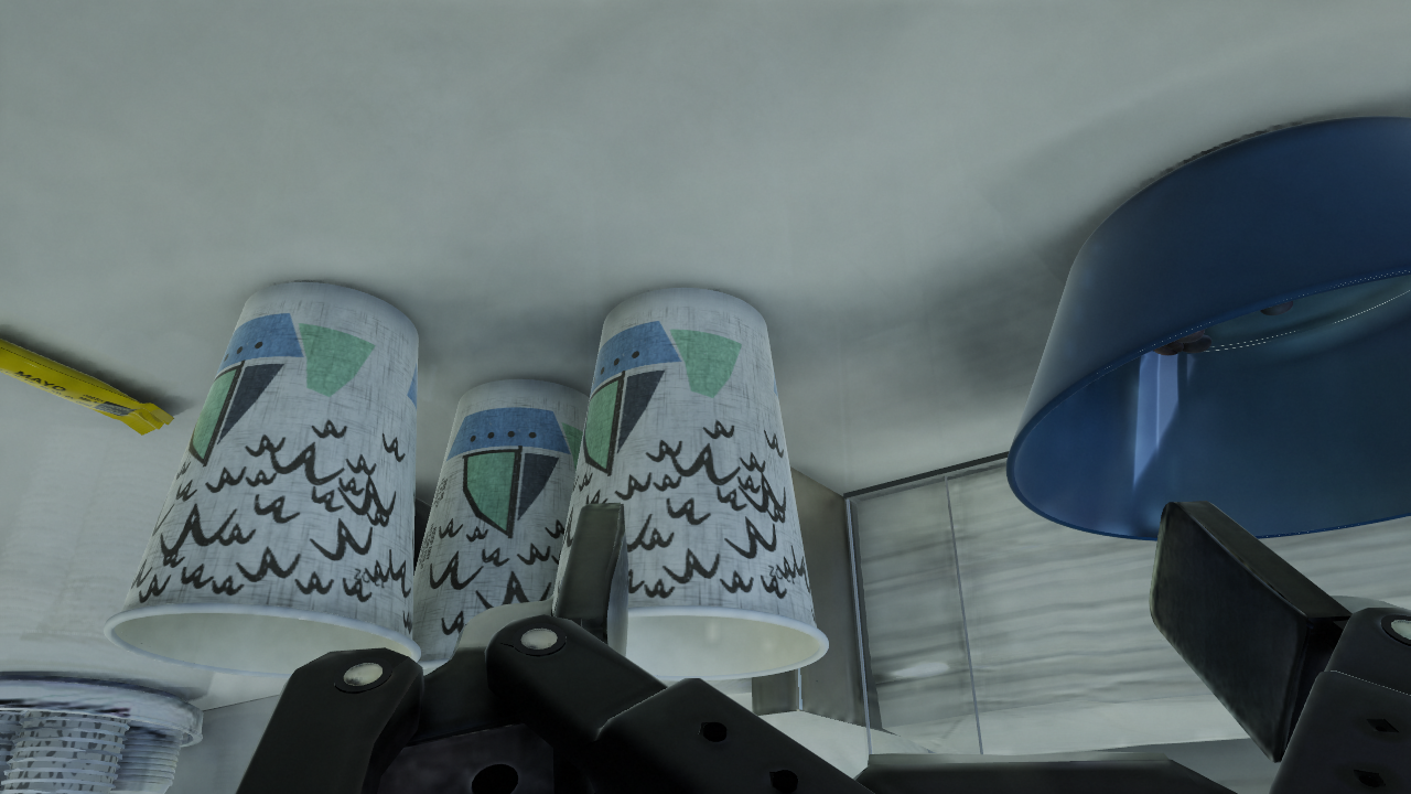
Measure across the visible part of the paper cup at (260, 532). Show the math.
Physical span ≈ 13.0 cm
Opposite edges: (259, 290), (262, 677)
Apparent span = √((262 − 259)² + (677 − 290)²) = 387 px
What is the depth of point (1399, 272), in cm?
20.3
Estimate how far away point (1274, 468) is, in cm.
34.8
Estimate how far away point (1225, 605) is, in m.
0.138
